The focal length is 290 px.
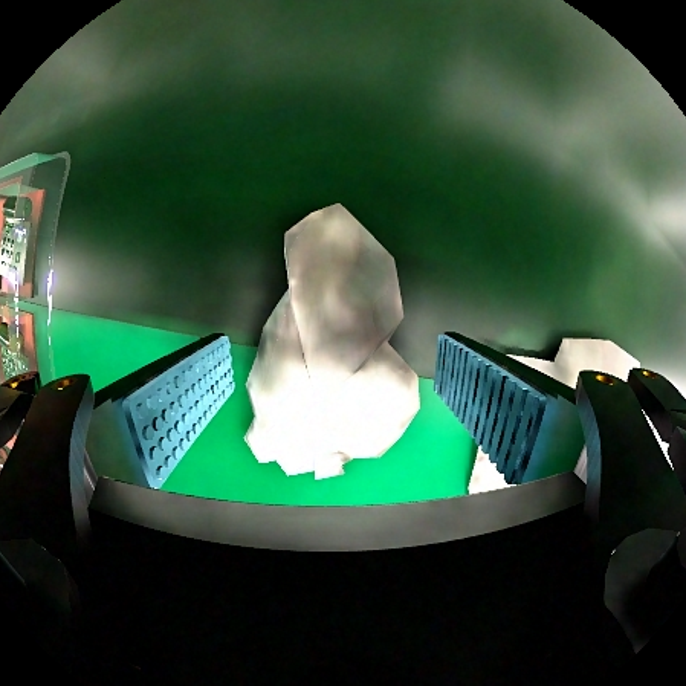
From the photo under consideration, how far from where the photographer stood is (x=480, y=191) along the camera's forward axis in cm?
11.6

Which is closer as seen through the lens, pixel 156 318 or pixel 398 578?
pixel 398 578

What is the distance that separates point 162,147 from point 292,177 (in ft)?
0.249

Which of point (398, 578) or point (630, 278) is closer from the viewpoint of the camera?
point (398, 578)

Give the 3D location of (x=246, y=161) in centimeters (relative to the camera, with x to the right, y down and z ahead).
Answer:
(-4.4, -8.4, 11.0)

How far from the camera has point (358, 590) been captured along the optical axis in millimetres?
14

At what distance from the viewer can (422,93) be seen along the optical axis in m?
0.103

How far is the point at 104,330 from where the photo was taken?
0.123 m

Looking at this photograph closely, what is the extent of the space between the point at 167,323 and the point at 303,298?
3.19 inches

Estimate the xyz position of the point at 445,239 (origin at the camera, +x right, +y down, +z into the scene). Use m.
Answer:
(0.047, -0.048, 0.121)

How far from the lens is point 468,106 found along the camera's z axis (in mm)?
104

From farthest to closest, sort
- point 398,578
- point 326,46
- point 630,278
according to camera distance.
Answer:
point 630,278 > point 326,46 > point 398,578

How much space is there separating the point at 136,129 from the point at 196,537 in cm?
18.9

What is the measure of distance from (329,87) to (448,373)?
141mm

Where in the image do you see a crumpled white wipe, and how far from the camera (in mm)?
[344,284], 97 mm

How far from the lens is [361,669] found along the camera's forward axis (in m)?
0.008

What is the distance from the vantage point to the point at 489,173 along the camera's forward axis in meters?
0.113

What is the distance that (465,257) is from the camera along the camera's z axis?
0.405ft
